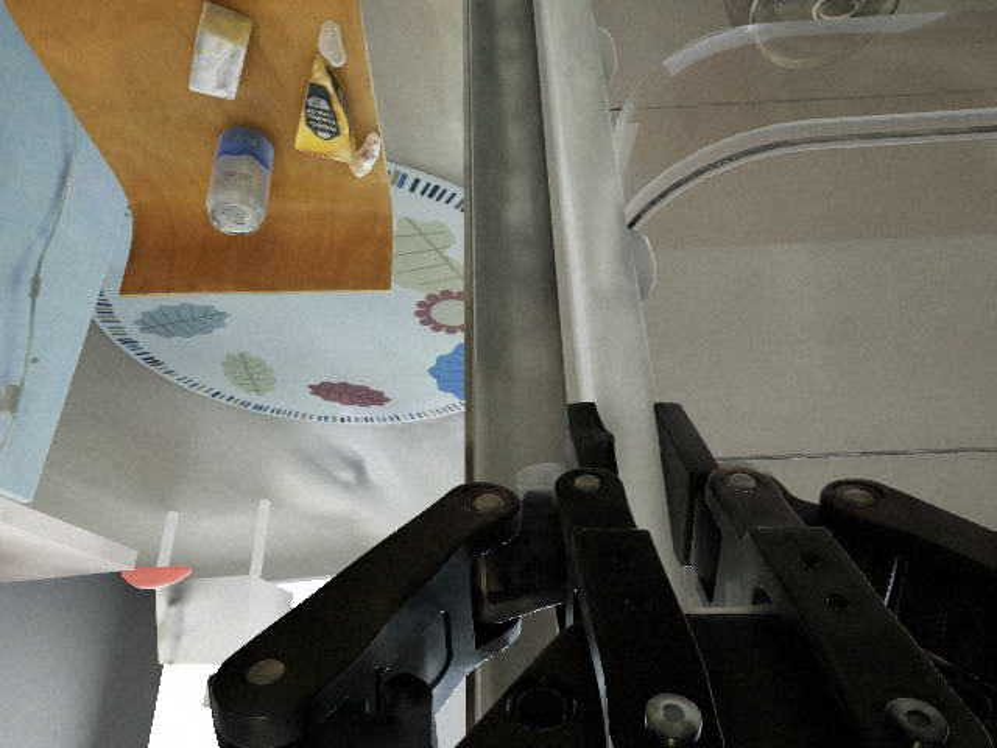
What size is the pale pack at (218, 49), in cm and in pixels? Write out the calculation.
Real span ≈ 8.8 cm
Endpoints: (209, 94), (228, 9)
Span in pixels = √((228 − 209)² + (94 − 9)²) = 87 px
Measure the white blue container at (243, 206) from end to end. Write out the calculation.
Real span ≈ 12.9 cm
Endpoints: (231, 234), (249, 128)
Span in pixels = √((249 − 231)² + (234 − 128)²) = 108 px
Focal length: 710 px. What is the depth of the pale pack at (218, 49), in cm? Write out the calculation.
Depth = focal length × real span ÷ span in pixels = 710 × 8.8 ÷ 87 = 71.8 cm
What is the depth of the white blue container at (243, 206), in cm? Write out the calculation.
Depth = focal length × real span ÷ span in pixels = 710 × 12.9 ÷ 108 = 84.8 cm
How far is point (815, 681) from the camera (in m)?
0.084
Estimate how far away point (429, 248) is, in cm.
194.2
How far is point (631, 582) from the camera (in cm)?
9.4
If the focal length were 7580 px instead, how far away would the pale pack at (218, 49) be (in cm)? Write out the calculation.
Depth = focal length × real span ÷ span in pixels = 7580 × 8.8 ÷ 87 = 766.7 cm
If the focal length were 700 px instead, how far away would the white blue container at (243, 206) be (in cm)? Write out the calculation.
Depth = focal length × real span ÷ span in pixels = 700 × 12.9 ÷ 108 = 83.6 cm
